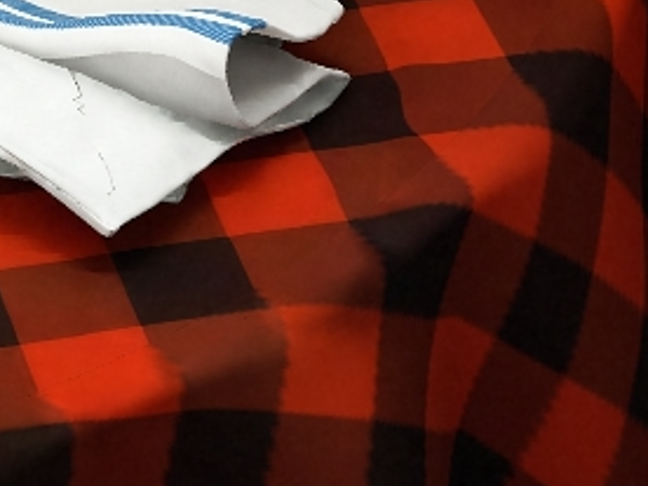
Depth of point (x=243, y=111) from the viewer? about 1.44 meters
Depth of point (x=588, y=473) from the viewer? about 1.53 meters
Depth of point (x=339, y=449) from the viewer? about 1.41 meters
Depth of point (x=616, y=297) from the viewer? about 1.52 meters
